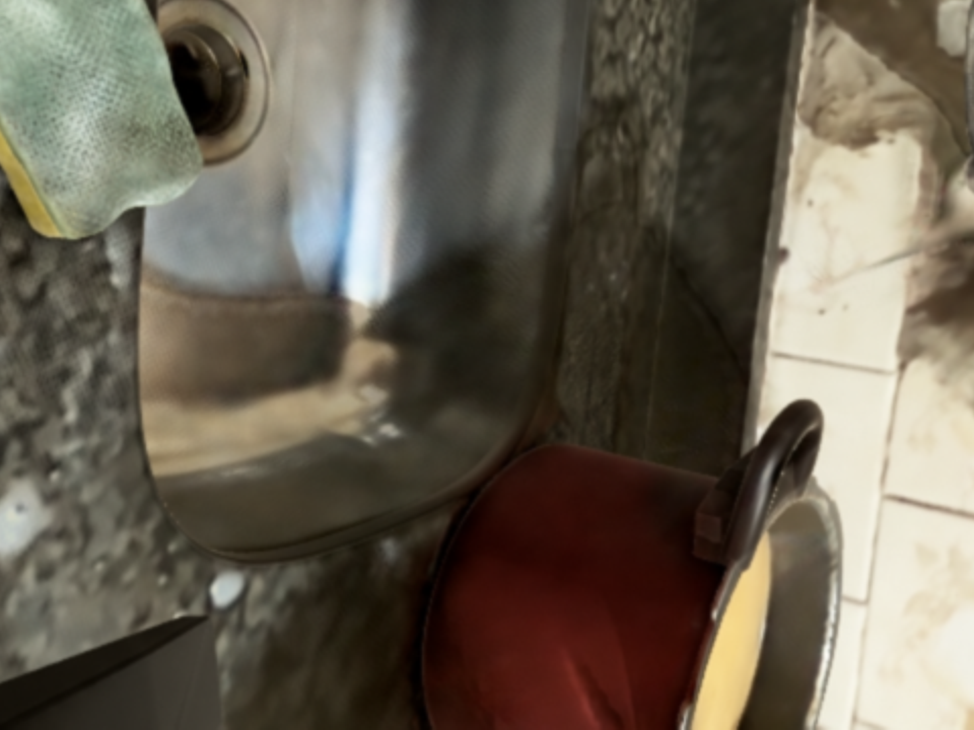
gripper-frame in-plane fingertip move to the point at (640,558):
right 0.053 m, then down 0.179 m
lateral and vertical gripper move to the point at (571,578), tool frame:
right 0.019 m, then down 0.194 m
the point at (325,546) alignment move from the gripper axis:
left 0.102 m, then down 0.169 m
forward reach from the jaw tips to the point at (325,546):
0.352 m
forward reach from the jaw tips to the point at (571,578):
0.363 m
